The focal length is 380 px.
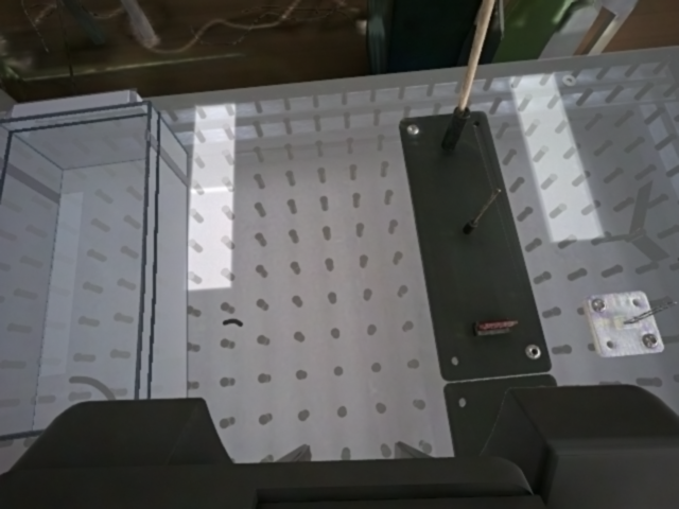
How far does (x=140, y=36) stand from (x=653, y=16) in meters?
1.823

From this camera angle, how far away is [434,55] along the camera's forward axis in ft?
3.062

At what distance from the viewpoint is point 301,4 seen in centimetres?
138.8

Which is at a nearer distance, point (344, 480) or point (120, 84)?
point (344, 480)

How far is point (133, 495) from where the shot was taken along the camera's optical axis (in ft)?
0.125

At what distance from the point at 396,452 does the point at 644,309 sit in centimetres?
20.9

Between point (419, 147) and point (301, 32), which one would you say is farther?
point (301, 32)

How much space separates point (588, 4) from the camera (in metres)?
0.570

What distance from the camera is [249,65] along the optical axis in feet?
4.285

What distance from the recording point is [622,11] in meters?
0.635

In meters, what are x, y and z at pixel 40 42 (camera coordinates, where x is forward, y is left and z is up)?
(1.371, 1.091, 0.773)

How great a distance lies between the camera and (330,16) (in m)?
1.365

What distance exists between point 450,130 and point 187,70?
132.6cm

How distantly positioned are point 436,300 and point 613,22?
72.4cm

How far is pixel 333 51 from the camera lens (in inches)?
51.70

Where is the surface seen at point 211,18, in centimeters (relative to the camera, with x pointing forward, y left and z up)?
(138.1, 47.0, 86.9)

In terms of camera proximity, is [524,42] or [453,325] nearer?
[453,325]
